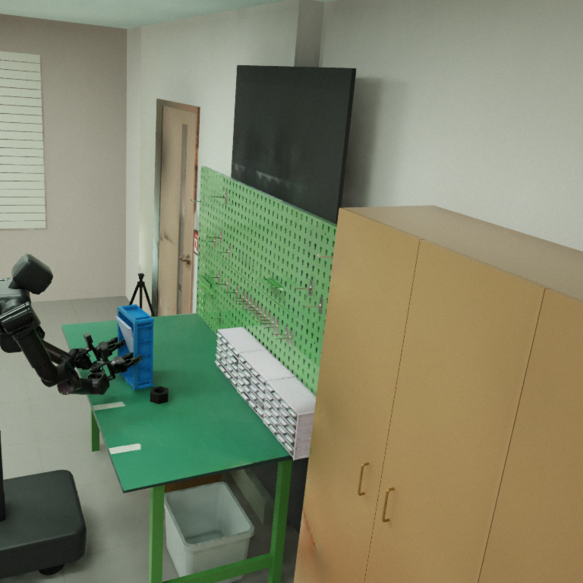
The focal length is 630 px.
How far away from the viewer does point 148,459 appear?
265.8cm

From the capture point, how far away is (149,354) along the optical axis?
10.584ft

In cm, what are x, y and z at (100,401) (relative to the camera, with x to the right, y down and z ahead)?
(-93.1, 53.5, 309.4)

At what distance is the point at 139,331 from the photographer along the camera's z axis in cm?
314.8

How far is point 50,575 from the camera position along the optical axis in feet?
10.260

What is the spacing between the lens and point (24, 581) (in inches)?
120.95

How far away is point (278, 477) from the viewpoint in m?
2.980

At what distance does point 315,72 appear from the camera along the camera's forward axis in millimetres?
2860

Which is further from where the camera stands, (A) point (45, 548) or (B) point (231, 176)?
(B) point (231, 176)

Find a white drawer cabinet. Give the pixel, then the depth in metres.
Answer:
(232, 345), 3.323 metres

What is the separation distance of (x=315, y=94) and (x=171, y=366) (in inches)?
65.28

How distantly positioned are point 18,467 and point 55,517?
3.151 ft

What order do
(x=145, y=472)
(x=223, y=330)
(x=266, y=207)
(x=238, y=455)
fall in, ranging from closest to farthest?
1. (x=145, y=472)
2. (x=238, y=455)
3. (x=266, y=207)
4. (x=223, y=330)

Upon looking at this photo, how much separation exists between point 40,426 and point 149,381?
1616mm

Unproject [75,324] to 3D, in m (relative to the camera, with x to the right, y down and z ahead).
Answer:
(-1.359, 0.208, 3.994)

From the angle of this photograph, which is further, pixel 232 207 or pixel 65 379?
pixel 232 207

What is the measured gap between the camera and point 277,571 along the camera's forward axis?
10.270 ft

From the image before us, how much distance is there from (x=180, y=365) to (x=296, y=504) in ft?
3.222
